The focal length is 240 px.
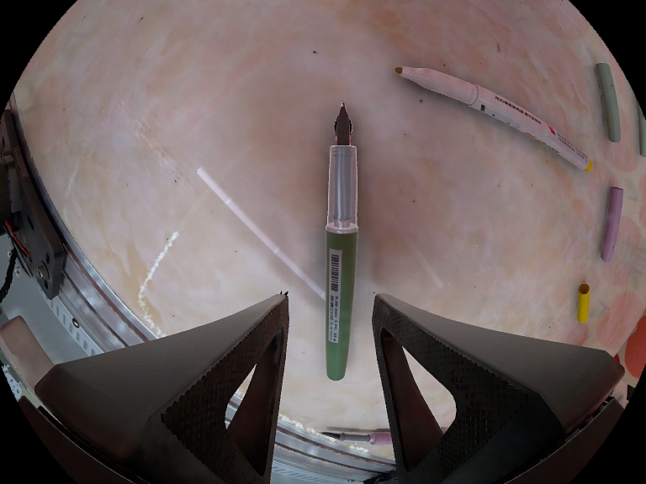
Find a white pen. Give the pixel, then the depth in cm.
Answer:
[490,100], 6.4 cm

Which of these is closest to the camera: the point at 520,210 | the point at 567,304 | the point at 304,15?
the point at 304,15

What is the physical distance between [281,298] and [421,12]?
0.423 ft

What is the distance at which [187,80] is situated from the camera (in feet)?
0.234

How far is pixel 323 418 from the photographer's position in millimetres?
139

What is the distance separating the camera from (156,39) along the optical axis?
0.203 ft

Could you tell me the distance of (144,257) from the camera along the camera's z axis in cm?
9.7

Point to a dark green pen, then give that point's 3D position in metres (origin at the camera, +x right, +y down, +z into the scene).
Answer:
[338,323], at (0.006, 0.033, 0.093)

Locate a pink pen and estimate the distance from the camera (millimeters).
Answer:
[352, 435], 138 millimeters

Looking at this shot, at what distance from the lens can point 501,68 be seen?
6.6 centimetres

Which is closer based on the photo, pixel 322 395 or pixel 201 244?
pixel 201 244

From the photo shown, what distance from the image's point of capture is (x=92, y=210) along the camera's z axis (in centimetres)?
8.9

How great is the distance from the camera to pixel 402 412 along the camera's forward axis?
5.4cm

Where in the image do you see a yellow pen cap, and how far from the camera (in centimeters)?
(580, 307), 10.4 centimeters

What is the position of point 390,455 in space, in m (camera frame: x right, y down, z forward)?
(0.072, 0.228, 0.173)

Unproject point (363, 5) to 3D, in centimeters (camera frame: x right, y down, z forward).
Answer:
(1.7, -9.6, 6.1)

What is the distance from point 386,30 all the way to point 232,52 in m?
0.062

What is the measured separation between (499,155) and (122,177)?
0.176 meters

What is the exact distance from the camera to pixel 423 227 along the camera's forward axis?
9.2 centimetres

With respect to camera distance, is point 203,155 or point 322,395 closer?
point 203,155

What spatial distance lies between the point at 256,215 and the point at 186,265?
44 mm
